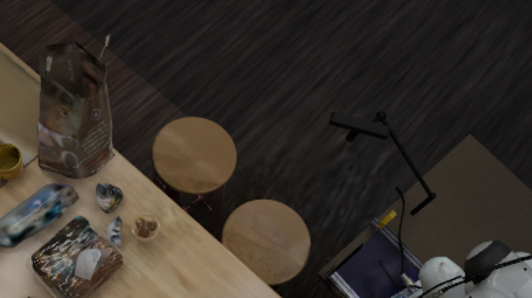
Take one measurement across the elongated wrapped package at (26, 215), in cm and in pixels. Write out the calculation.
True size ~ 10.0 cm
Endpoints: (19, 204), (37, 233)
Size in pixels = sqrt((37 - 19)**2 + (233 - 204)**2) = 34 px
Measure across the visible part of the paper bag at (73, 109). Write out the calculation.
True size ~ 39.7 cm
Endpoints: (72, 41), (76, 178)
Size in pixels = sqrt((76 - 72)**2 + (178 - 41)**2) = 137 px
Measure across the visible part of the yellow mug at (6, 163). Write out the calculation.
True size ~ 10.7 cm
Endpoints: (6, 143), (6, 178)
Size in pixels = 178 - 143 = 35 px
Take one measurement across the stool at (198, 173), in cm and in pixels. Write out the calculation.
True size ~ 29.7 cm
Endpoints: (151, 162), (226, 181)
Size in pixels = sqrt((226 - 151)**2 + (181 - 162)**2) = 77 px
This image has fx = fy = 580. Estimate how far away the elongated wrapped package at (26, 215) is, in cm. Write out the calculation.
Distance from the camera = focal length * true size / size in pixels = 580 * 10.0 / 34 = 170.6 cm
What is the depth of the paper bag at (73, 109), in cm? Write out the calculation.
Distance from the camera = focal length * true size / size in pixels = 580 * 39.7 / 137 = 168.1 cm
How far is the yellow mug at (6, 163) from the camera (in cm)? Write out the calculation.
Distance from the camera = focal length * true size / size in pixels = 580 * 10.7 / 35 = 177.3 cm
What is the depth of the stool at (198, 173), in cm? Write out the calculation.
Distance from the camera = focal length * true size / size in pixels = 580 * 29.7 / 77 = 223.7 cm
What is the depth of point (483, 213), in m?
2.084
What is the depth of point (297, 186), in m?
2.986
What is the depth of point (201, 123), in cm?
232.5
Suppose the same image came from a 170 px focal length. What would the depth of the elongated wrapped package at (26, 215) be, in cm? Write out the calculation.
Distance from the camera = focal length * true size / size in pixels = 170 * 10.0 / 34 = 50.0 cm
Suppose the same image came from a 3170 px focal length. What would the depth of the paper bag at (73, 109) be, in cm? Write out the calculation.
Distance from the camera = focal length * true size / size in pixels = 3170 * 39.7 / 137 = 918.6 cm
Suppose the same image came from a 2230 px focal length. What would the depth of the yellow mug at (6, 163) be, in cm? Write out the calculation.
Distance from the camera = focal length * true size / size in pixels = 2230 * 10.7 / 35 = 681.7 cm
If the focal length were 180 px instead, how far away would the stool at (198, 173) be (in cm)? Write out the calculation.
Distance from the camera = focal length * true size / size in pixels = 180 * 29.7 / 77 = 69.4 cm
